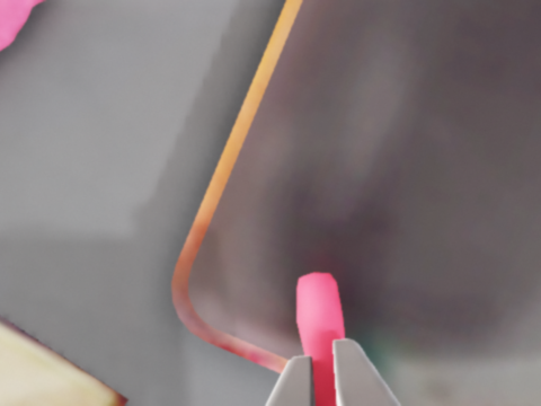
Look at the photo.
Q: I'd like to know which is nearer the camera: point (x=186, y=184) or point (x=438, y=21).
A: point (x=438, y=21)
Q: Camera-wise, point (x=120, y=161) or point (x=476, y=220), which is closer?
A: point (x=476, y=220)
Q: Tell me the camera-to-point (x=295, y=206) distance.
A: 15 cm
